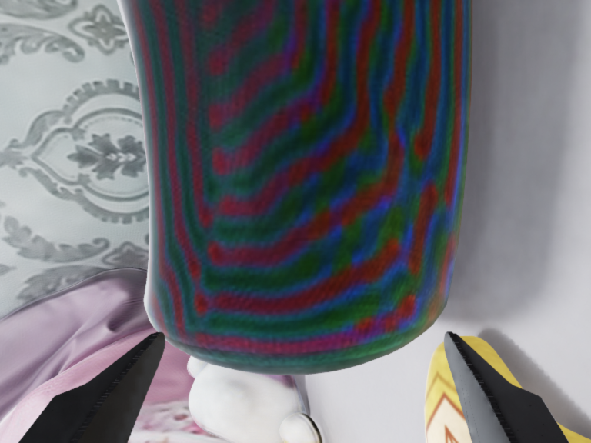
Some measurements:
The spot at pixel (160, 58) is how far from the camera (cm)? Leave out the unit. 15.1
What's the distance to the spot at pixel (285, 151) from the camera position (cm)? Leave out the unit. 13.7
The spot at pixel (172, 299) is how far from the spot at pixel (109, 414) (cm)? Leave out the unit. 6.8
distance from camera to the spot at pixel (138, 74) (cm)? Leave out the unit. 17.1
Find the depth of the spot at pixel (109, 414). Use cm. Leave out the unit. 10.3
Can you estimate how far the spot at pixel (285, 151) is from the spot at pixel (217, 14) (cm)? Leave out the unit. 5.1
